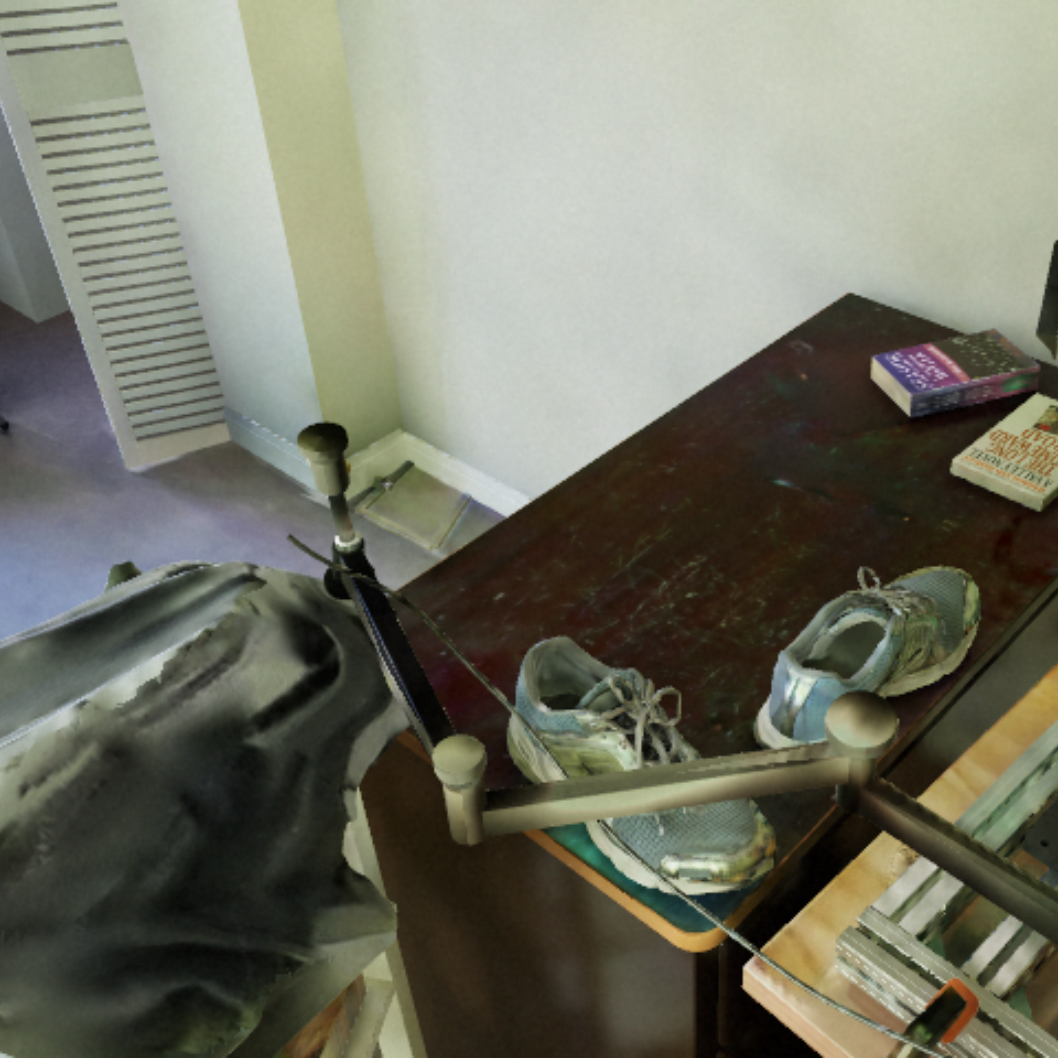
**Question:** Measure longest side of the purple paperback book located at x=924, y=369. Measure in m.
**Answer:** ~0.18 meters

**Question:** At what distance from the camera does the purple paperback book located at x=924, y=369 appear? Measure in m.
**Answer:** ~1.50 meters

